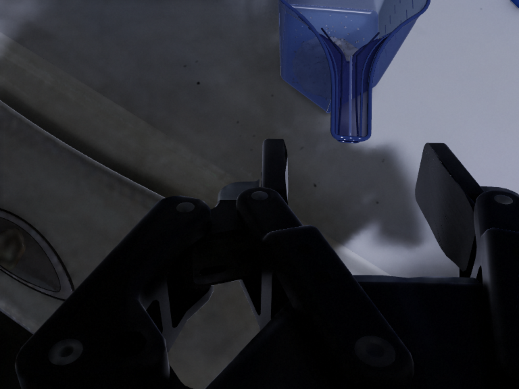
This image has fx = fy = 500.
Teleop check: in the wrist view, should I jog up or down to line up with point column 306, row 204, and how far? Use inches. Tell me briefly.
2.2 in down in the wrist view.
Teleop check: in the wrist view, should I jog up or down to line up with point column 360, row 231, and how far? Use inches. Tell me briefly.
2.5 in down in the wrist view.
Before grasping point column 360, row 231, should you move the gripper right?
yes
what sideways move puts the gripper in line with point column 464, row 89? Use inches. Tell me briefly.
Maybe 3.1 in to the right.
How far to the side of the end effector does point column 306, row 204 lie? Use inches. Tell me briefly.
0.3 in to the left, approximately.
